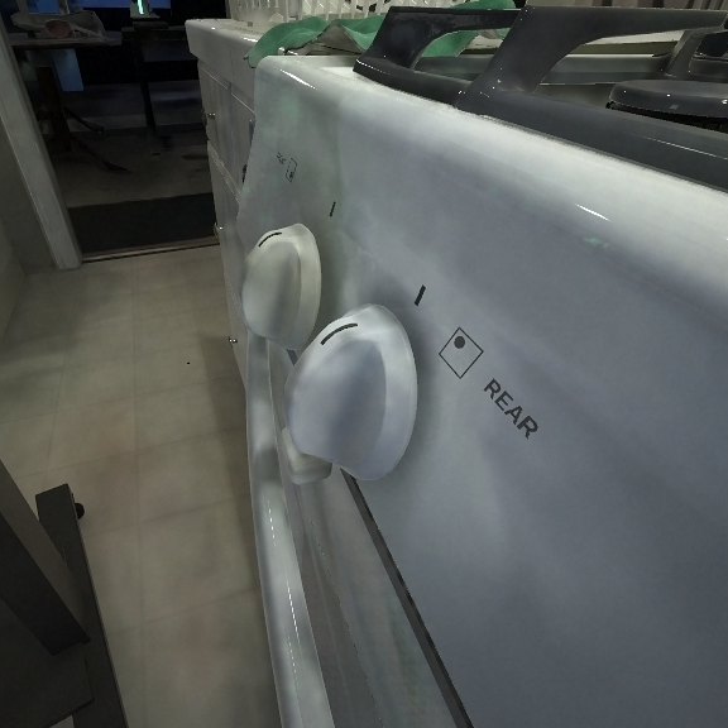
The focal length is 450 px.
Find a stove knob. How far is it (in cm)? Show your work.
Pixel: (372, 381)
Opposite edges: (298, 358), (415, 413)
Span in the image = sqrt((415 - 298)^2 + (413 - 358)^2) = 129 px
Actual span ≈ 3.7 cm
Depth = focal length * actual span / span in the image = 450 * 3.7 / 129 = 12.9 cm
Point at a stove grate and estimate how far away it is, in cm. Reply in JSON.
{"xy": [517, 60], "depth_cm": 14.6}
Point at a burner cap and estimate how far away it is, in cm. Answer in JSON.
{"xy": [667, 96], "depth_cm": 18.2}
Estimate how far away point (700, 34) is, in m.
0.25
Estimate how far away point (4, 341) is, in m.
1.61
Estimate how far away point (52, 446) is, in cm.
122.7
